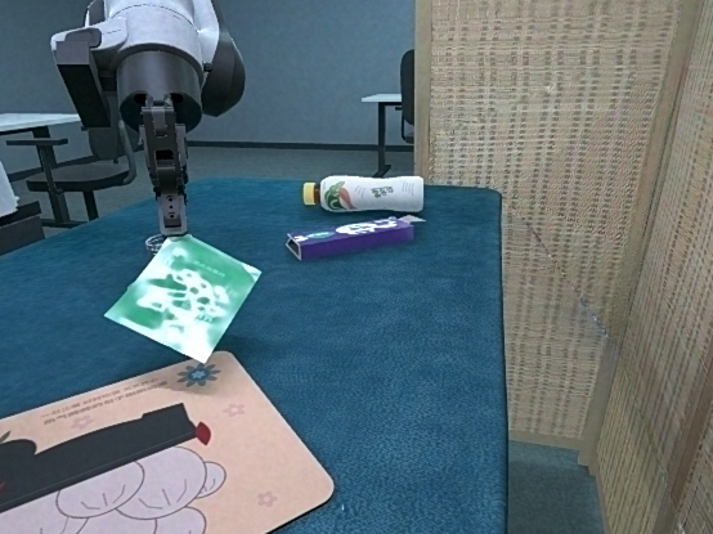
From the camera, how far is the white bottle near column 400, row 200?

Close to 844mm.

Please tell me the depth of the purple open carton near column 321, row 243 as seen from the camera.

It's 672mm away.

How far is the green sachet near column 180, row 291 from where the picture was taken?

Depth: 403mm.

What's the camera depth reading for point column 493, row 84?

991mm.

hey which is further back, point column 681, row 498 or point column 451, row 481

Point column 681, row 498 is more distant.

